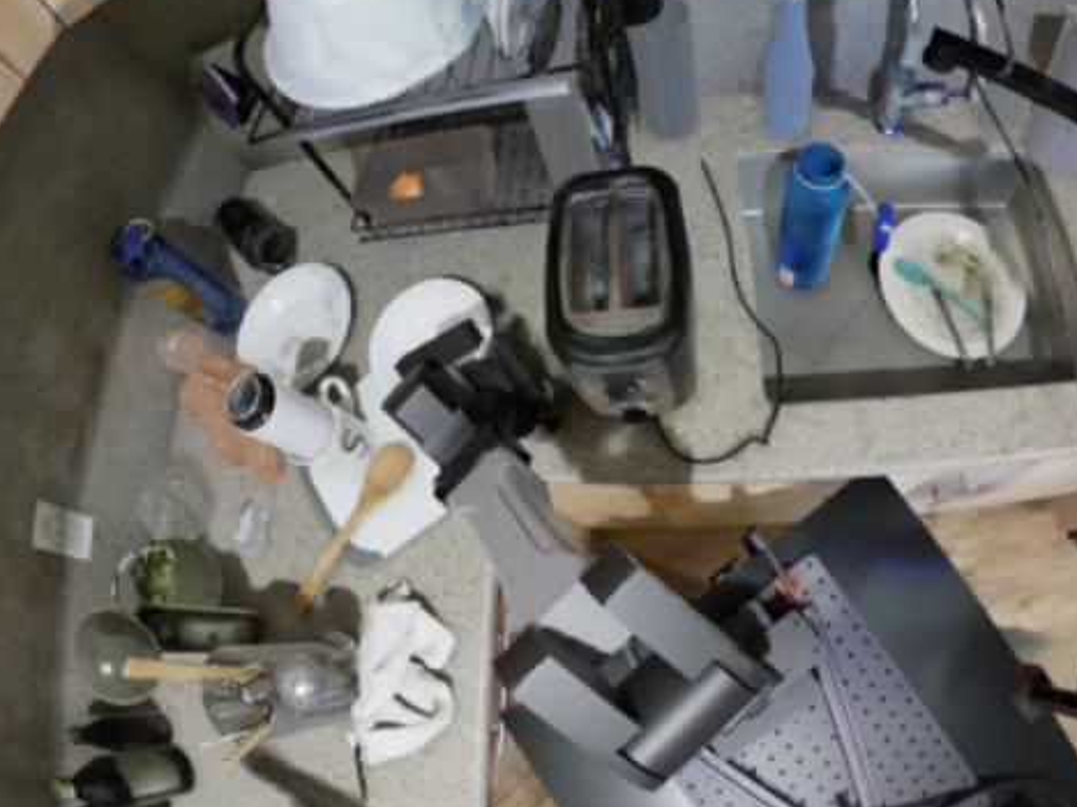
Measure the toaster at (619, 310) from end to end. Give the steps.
Real span ~ 29.0 cm
Edge pixels: (615, 168), (623, 419)
Apparent span = sqrt((623 - 615)**2 + (419 - 168)**2) = 251 px
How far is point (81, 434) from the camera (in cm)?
70.1
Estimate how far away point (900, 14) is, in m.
0.71
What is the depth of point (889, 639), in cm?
61.2
